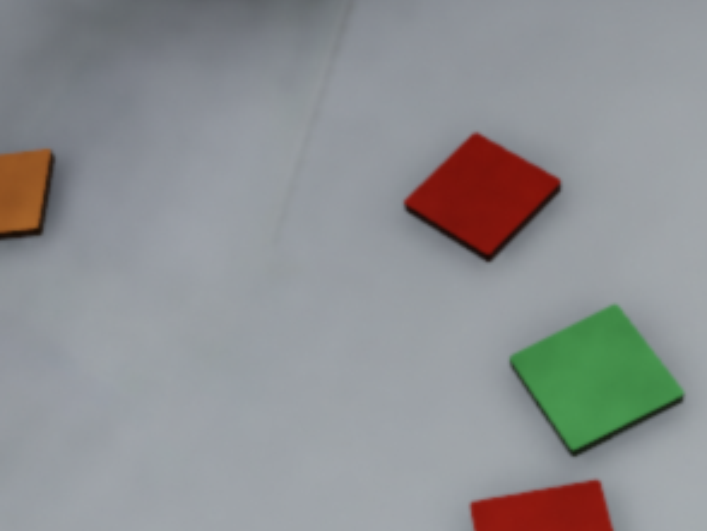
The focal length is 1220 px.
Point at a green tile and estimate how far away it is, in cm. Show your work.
Location: (607, 380)
Endpoints: (539, 407), (652, 350)
Apparent size = √((652 - 539)² + (407 - 350)²) = 127 px
Real size ≈ 2.5 cm
Distance from the camera = focal length · real size / apparent size = 1220 · 2.5 / 127 = 24.0 cm
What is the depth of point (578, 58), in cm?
28.4
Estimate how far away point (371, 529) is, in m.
0.23
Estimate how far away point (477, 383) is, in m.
0.25
